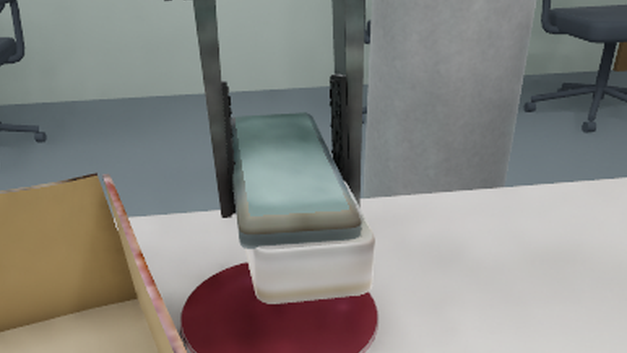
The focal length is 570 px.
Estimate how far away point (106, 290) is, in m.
0.27
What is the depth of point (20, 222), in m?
0.24
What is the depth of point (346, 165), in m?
0.23
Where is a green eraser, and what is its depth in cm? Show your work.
Pixel: (311, 210)
Endpoints: (235, 212), (355, 200)
Size in pixels = √((355 - 235)² + (212 - 200)²) = 121 px
Actual size ≈ 4.2 cm
Depth = focal length × actual size / size in pixels = 570 × 4.2 / 121 = 19.8 cm
